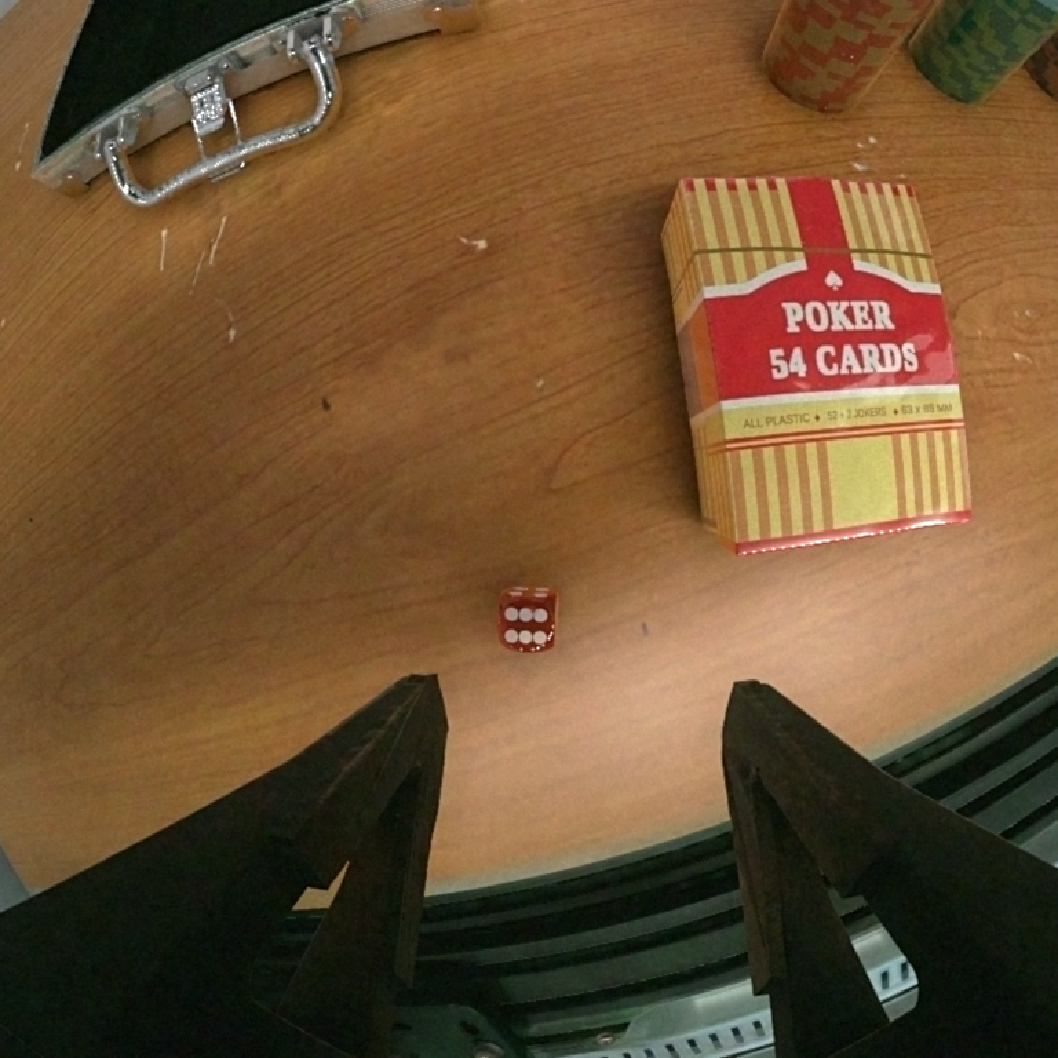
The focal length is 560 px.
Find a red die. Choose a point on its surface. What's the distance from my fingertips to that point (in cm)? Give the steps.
Where the fingertips would meet: at (584, 712), depth ≈ 9.3 cm
Red die: at (529, 623), depth ≈ 15.1 cm
Forward = object depth - fingertip depth = 15.1 - 9.3 = 5.8 cm
Right of the fingertips ≈ -1.5 cm
Down from the fingertips ≈ -0.6 cm
Distance = sqrt(forward^2 + right^2 + down^2) = sqrt(5.8^2 + (-1.5)^2 + (-0.6)^2) = 6.0 cm
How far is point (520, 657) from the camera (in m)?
0.168
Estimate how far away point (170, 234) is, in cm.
15.6
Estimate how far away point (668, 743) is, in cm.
17.0
